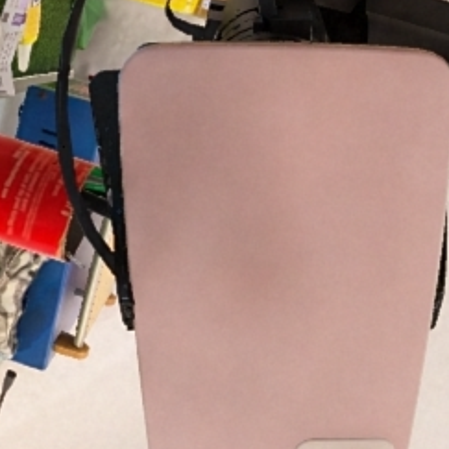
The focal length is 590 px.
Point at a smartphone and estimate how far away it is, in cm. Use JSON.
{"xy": [255, 241], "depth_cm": 13.4}
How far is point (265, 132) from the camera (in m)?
0.124
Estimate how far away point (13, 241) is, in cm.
35.2
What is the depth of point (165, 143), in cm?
12.5
